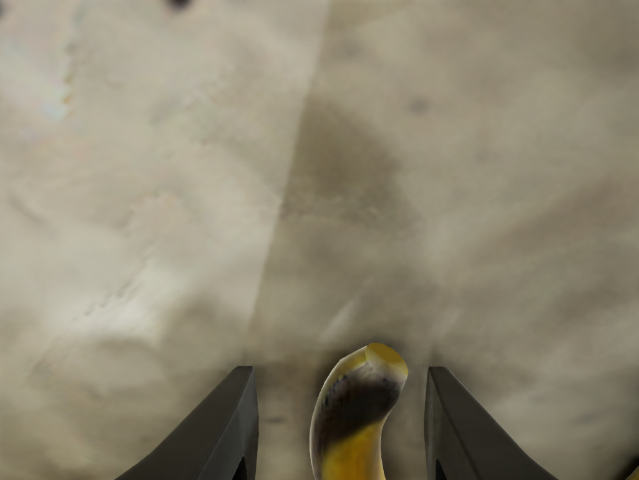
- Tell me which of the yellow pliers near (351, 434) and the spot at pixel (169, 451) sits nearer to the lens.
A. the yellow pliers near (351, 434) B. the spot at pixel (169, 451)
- B. the spot at pixel (169, 451)
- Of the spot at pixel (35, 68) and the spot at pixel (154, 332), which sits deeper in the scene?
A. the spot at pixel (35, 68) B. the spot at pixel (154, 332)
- B. the spot at pixel (154, 332)
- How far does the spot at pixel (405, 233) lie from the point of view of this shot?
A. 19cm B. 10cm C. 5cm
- B. 10cm
